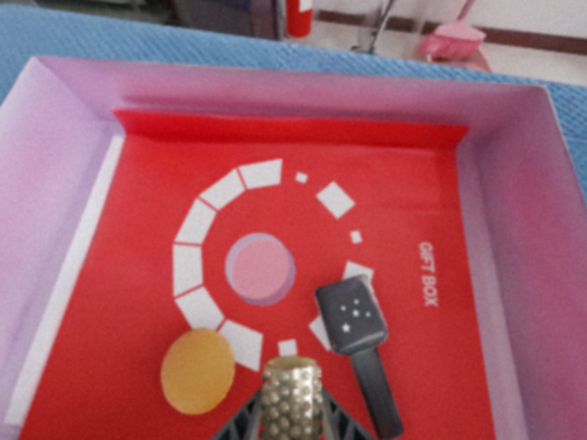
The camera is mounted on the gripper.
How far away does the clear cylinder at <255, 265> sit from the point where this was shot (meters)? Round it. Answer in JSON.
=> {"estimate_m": 0.16}
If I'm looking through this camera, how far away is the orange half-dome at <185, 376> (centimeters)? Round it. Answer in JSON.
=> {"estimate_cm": 17}
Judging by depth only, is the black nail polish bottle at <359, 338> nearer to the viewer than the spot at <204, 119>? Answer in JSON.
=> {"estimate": true}
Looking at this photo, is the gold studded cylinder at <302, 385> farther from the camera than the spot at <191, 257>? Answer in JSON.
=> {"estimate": false}
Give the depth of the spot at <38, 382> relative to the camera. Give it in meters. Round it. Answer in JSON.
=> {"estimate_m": 0.18}
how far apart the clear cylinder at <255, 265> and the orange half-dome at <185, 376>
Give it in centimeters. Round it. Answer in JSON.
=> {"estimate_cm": 7}
